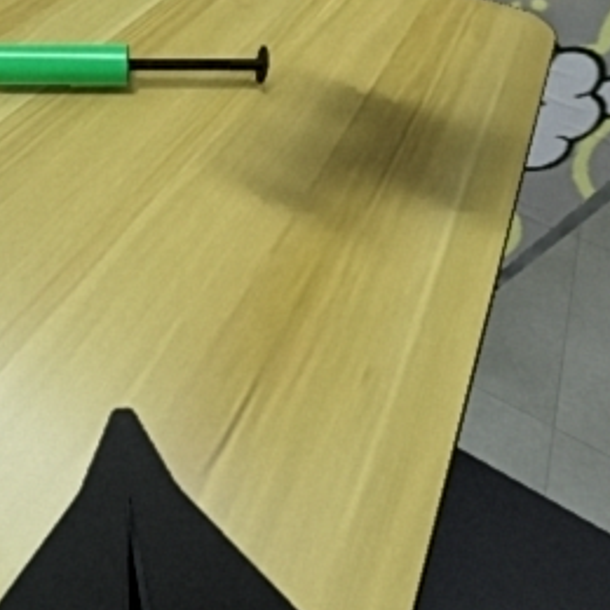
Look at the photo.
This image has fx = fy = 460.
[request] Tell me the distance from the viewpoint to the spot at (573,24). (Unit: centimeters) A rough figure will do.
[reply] 57 centimeters
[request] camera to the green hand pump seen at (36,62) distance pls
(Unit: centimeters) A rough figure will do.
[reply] 28 centimeters
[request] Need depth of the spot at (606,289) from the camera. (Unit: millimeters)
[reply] 1518 millimeters
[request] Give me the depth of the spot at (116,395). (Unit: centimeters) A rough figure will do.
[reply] 22 centimeters
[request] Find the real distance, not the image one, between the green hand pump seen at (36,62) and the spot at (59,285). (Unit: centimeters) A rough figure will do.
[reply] 19 centimeters
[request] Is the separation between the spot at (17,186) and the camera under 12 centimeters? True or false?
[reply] False
